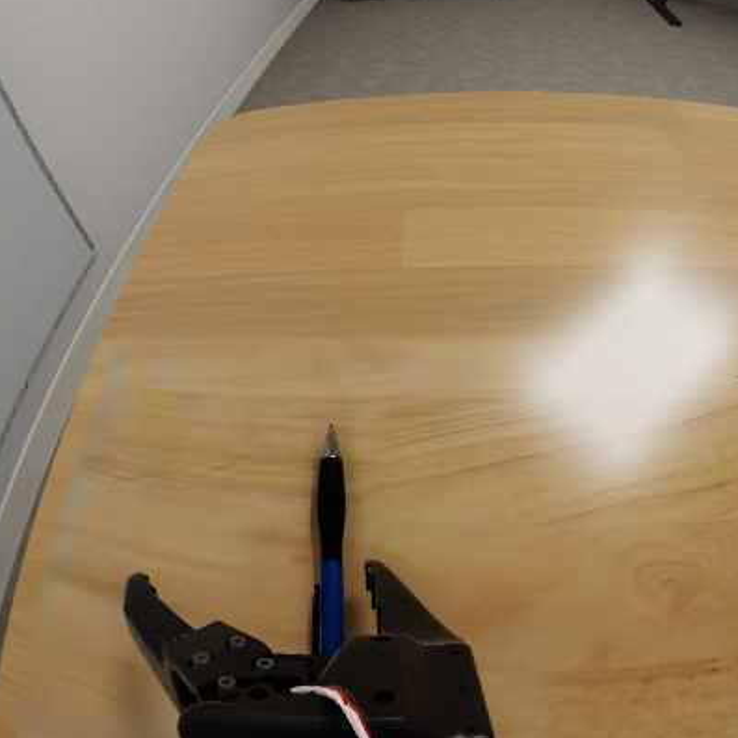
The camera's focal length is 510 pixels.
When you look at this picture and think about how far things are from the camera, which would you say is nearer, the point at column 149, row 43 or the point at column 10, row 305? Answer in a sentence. Between the point at column 149, row 43 and the point at column 10, row 305, the one closer to the camera is the point at column 10, row 305.
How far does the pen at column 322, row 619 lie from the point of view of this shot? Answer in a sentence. The depth of the pen at column 322, row 619 is 0.179 m.
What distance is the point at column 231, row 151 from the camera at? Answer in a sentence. The camera is separated from the point at column 231, row 151 by 0.380 m.
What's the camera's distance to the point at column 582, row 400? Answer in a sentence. Relative to the camera, the point at column 582, row 400 sits at a depth of 0.223 m.
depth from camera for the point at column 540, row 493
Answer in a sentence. In camera coordinates, the point at column 540, row 493 has a depth of 0.203 m.
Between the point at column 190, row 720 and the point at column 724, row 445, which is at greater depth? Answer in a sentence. Depth comparison of the point at column 190, row 720 and the point at column 724, row 445: the farther is the point at column 724, row 445.
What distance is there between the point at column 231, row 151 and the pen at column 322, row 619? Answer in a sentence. The vector from the point at column 231, row 151 to the pen at column 322, row 619 has a length of 0.351 m.
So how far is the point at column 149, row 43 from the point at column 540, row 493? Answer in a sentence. The straight-line distance between the point at column 149, row 43 and the point at column 540, row 493 is 1.749 m.
